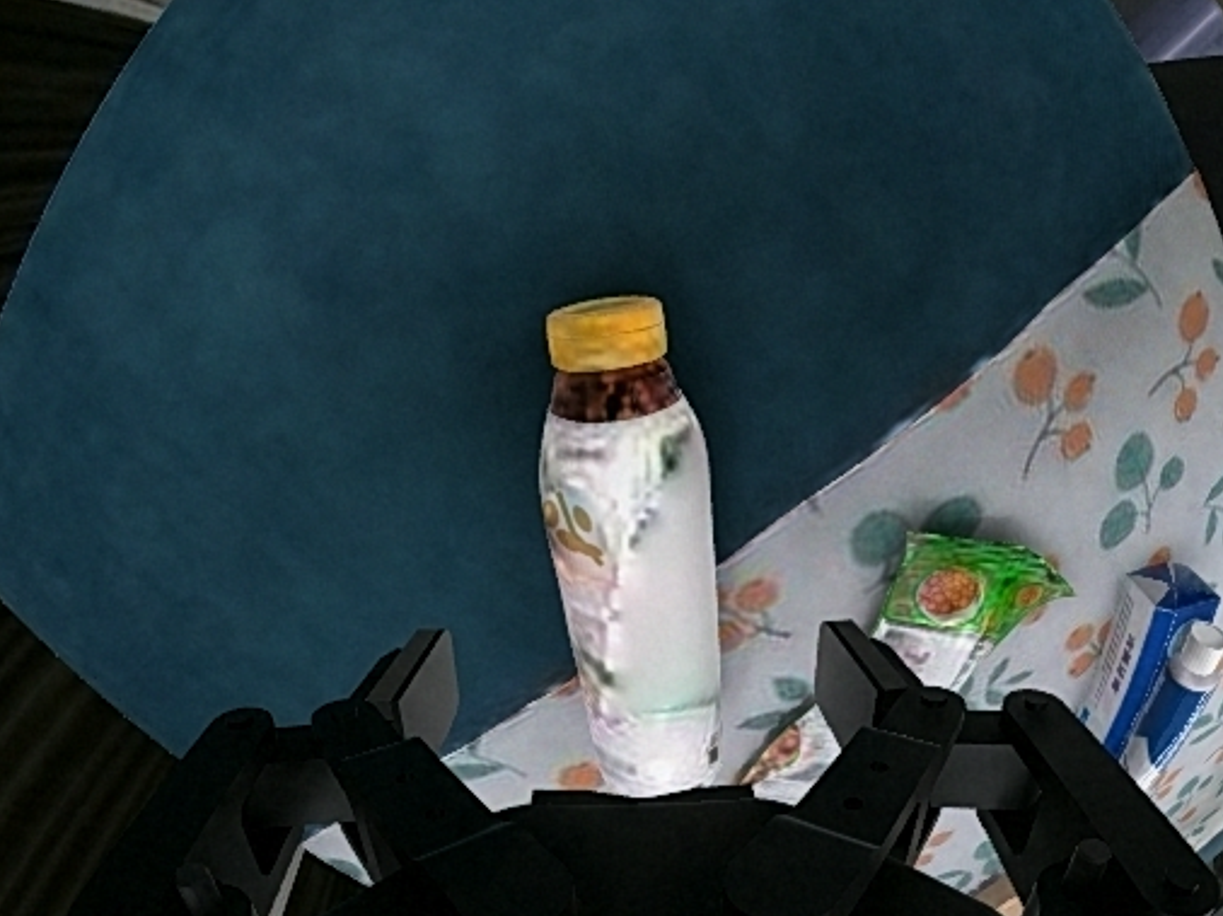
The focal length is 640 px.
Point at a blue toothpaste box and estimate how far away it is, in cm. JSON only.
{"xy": [1151, 619], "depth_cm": 27.8}
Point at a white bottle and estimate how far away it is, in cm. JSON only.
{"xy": [644, 624], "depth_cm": 22.4}
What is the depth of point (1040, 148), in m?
0.214
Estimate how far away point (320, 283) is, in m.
0.227
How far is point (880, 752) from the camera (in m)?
0.077
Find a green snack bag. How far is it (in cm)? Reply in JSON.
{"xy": [992, 581], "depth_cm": 27.7}
